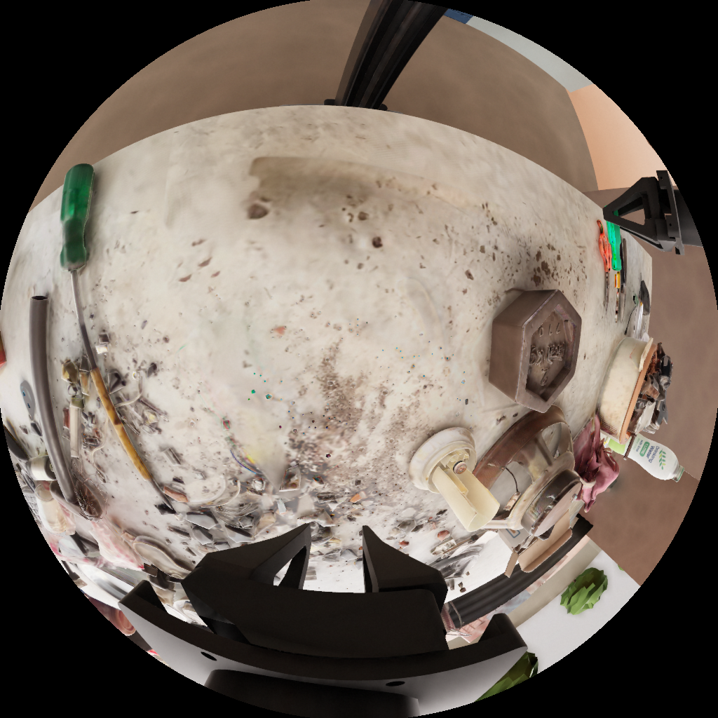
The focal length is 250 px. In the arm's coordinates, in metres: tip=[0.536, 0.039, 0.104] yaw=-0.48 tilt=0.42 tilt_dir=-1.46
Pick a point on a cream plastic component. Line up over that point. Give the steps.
Cream plastic component: at (436, 456)
Going straight down, the gripper lands at: (320, 459)
Gap right in the image ≈ 0.093 m
Gap up in the image ≈ -0.003 m
Image right, in the arm's axes = (cos(yaw), sin(yaw)) = (cos(-0.48), sin(-0.48)) = (0.887, -0.462)
Image up, in the arm's axes = (-sin(yaw), cos(yaw)) = (0.462, 0.887)
Move = gap right × image right + gap up × image up = 0.093 × (0.887, -0.462) + (-0.003) × (0.462, 0.887) = (0.081, -0.046) m
New position = tip + move = (0.536, 0.039) + (0.081, -0.046) = (0.617, -0.007) m
Length of the move = √(0.081² + (-0.046)²) = 0.093 m
Lined up already (within 0.02 m)? 0.093 ≥ 0.02, so no
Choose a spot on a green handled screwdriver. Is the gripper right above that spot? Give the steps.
Green handled screwdriver: at (139, 463)
Going straight down, the gripper lands at: (320, 459)
Gap right in the image ≈ -0.160 m
Gap up in the image ≈ 0.005 m
Image right, in the arm's axes = (cos(yaw), sin(yaw)) = (cos(-0.48), sin(-0.48)) = (0.887, -0.462)
Image up, in the arm's axes = (-sin(yaw), cos(yaw)) = (0.462, 0.887)
Move = gap right × image right + gap up × image up = -0.160 × (0.887, -0.462) + 0.005 × (0.462, 0.887) = (-0.140, 0.078) m
New position = tip + move = (0.536, 0.039) + (-0.140, 0.078) = (0.396, 0.117) m
Length of the move = √((-0.140)² + 0.078²) = 0.160 m
Lined up (within 0.02 m)? 0.160 ≥ 0.02, so no
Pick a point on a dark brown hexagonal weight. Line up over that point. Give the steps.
Dark brown hexagonal weight: at (523, 369)
Going straight down, the gripper lands at: (320, 459)
Gap right in the image ≈ 0.149 m
Gap up in the image ≈ 0.076 m
Image right, in the arm's axes = (cos(yaw), sin(yaw)) = (cos(-0.48), sin(-0.48)) = (0.887, -0.462)
Image up, in the arm's axes = (-sin(yaw), cos(yaw)) = (0.462, 0.887)
Move = gap right × image right + gap up × image up = 0.149 × (0.887, -0.462) + 0.076 × (0.462, 0.887) = (0.167, -0.001) m
New position = tip + move = (0.536, 0.039) + (0.167, -0.001) = (0.703, 0.038) m
Length of the move = √(0.167² + (-0.001)²) = 0.167 m
Lined up already (within 0.02 m)? 0.167 ≥ 0.02, so no
